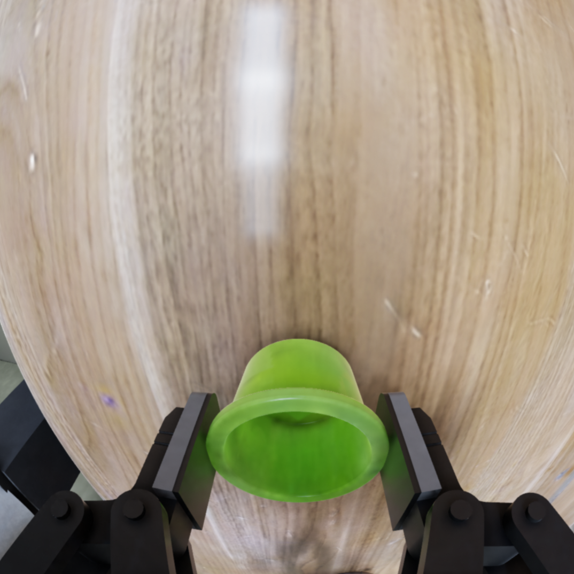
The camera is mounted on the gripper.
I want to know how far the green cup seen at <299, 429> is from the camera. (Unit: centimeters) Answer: 10.7
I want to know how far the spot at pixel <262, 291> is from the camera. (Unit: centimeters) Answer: 10.8
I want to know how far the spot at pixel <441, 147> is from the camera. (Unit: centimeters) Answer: 8.6
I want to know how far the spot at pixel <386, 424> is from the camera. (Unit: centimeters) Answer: 7.5
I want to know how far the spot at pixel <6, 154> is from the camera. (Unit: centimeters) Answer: 8.9
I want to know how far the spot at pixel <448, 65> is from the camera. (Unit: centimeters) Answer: 7.4
